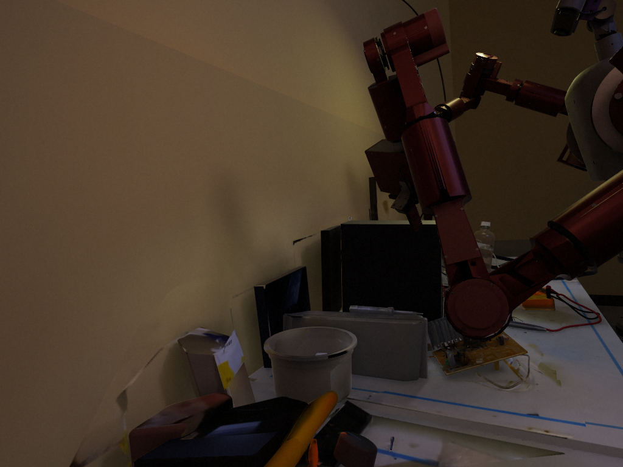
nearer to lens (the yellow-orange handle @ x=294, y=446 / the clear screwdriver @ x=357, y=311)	the yellow-orange handle
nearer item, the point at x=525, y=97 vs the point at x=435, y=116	the point at x=435, y=116
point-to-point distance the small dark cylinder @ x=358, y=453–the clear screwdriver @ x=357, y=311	31.1 cm
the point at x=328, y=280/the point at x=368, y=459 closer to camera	the point at x=368, y=459
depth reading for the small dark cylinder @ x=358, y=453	42.5 cm
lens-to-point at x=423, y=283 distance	81.3 cm
